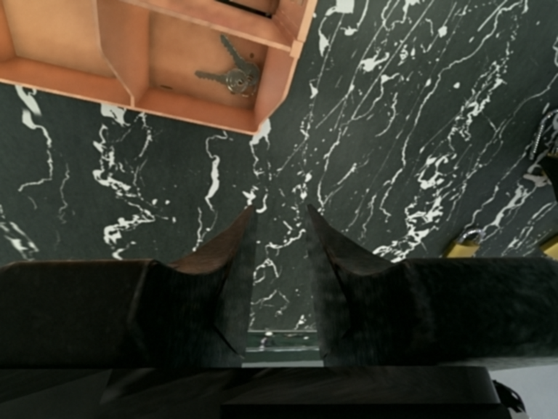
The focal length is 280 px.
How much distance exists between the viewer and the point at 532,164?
1.009ft

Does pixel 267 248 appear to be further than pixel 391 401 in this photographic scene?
Yes

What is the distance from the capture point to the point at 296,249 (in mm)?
351

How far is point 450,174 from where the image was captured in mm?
303

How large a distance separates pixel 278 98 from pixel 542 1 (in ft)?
0.73

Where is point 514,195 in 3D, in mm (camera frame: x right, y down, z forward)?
(280, -17, 335)

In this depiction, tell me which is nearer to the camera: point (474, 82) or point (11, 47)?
point (11, 47)

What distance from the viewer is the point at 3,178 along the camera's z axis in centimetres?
24.4

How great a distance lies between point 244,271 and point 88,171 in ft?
0.71

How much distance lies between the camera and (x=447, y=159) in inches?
11.38

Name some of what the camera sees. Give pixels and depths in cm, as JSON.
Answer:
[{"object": "brass padlock", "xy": [463, 245], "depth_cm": 36.7}]

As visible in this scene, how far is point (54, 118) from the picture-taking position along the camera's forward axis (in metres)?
0.22

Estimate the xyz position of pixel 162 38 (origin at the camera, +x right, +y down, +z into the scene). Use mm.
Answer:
(-78, -115, 190)

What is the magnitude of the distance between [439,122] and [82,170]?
1.061 feet

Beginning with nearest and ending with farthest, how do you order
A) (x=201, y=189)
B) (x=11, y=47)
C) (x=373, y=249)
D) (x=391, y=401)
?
(x=391, y=401) → (x=11, y=47) → (x=201, y=189) → (x=373, y=249)

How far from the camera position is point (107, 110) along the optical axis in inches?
8.59

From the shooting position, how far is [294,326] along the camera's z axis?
478 mm
